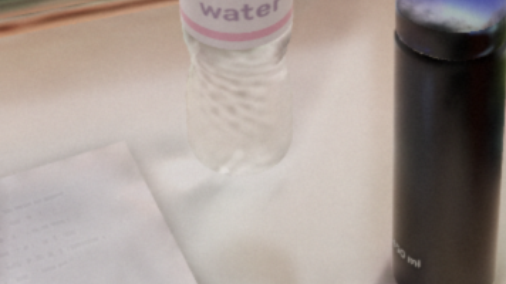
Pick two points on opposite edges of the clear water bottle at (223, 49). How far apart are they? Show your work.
Actual size ~ 5.9 cm
Endpoints: (187, 49), (286, 49)
Size in the image = 286 - 187 = 99 px
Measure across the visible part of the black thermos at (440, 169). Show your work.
Actual size ~ 6.3 cm
Endpoints: (392, 167), (501, 172)
Size in the image = sqrt((501 - 392)**2 + (172 - 167)**2) = 109 px
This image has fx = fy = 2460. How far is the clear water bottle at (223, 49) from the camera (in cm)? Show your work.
Distance = focal length * actual size / size in the image = 2460 * 5.9 / 99 = 146.6 cm
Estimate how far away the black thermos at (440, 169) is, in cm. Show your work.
Distance = focal length * actual size / size in the image = 2460 * 6.3 / 109 = 142.2 cm
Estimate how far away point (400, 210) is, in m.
1.43
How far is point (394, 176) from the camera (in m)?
1.42
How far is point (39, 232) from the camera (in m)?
1.49
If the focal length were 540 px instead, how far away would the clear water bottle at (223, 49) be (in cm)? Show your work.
Distance = focal length * actual size / size in the image = 540 * 5.9 / 99 = 32.2 cm
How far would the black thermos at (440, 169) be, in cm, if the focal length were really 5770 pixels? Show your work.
Distance = focal length * actual size / size in the image = 5770 * 6.3 / 109 = 333.5 cm
